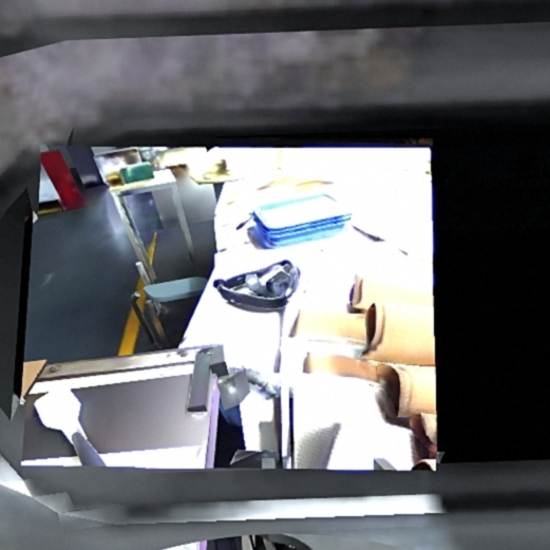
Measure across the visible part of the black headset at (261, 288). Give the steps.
Actual size ≈ 16.1 cm
Edges: (227, 299), (299, 278)
Apparent size = sqrt((299 - 227)^2 + (299 - 278)^2) = 75 px
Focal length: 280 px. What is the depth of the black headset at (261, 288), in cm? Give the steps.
Depth = focal length * actual size / apparent size = 280 * 16.1 / 75 = 60.1 cm
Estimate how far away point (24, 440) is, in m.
0.311
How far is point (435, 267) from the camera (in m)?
0.016
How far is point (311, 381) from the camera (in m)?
0.399
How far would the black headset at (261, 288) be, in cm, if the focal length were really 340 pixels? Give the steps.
Depth = focal length * actual size / apparent size = 340 * 16.1 / 75 = 73.0 cm
